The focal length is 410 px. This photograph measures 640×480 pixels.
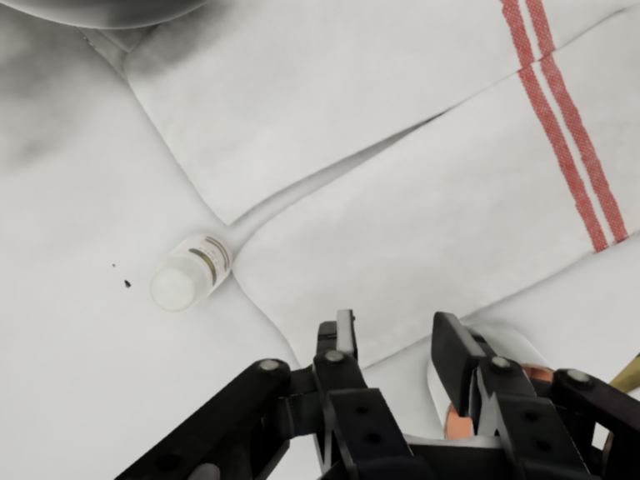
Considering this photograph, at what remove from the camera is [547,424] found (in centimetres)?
8.5

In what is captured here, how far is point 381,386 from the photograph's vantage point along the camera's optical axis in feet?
1.12

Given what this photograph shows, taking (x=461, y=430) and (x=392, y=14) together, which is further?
(x=461, y=430)

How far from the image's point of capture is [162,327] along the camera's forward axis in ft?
1.10

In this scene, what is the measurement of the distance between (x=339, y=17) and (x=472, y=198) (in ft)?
0.50

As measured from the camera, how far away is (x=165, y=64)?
0.28 metres

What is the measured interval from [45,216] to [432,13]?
31.6 centimetres

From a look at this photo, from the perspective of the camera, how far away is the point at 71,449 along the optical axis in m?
0.37

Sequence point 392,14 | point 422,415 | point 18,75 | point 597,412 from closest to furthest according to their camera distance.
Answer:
1. point 597,412
2. point 392,14
3. point 18,75
4. point 422,415

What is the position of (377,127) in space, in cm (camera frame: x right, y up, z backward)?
(4.0, 7.8, -28.5)

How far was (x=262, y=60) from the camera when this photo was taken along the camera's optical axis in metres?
0.28

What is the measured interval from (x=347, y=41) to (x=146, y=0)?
0.406 ft

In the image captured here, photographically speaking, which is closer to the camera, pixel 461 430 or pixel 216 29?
pixel 216 29

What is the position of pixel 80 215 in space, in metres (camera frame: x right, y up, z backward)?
(-0.184, 0.019, -0.314)

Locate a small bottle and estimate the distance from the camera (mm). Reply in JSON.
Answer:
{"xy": [206, 247], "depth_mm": 287}

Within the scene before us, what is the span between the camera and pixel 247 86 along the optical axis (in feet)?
0.92

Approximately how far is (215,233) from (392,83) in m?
0.17

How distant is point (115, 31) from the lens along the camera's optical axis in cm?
27.6
